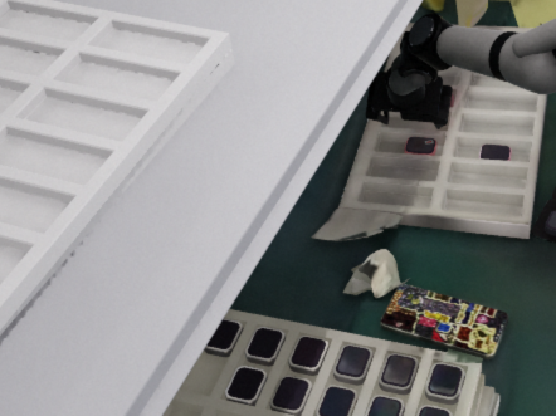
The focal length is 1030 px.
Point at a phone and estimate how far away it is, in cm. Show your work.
Position in the image: (478, 339)
Endpoints: (388, 304), (501, 337)
Size in the image = √((501 − 388)² + (337 − 304)²) = 118 px
Actual size ≈ 16.5 cm
Depth = focal length × actual size ÷ size in the image = 1030 × 16.5 ÷ 118 = 144.0 cm
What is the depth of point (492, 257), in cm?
150.5
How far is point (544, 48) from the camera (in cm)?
120.3
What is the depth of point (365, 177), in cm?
161.1
